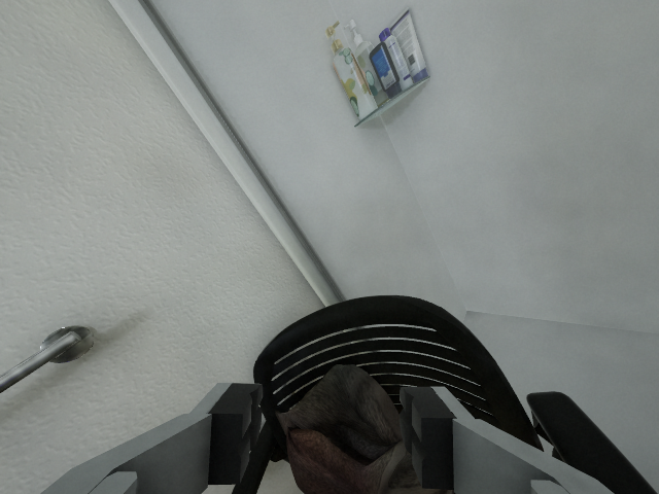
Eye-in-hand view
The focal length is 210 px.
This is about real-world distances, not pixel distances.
Between point (381, 330) and point (94, 86), the distance is 699 millimeters.
The real-world distance between point (26, 431) and point (19, 294) is approximately 201 millimeters.
Taking depth into account, point (545, 423) and point (278, 283) are 525 millimeters apart.
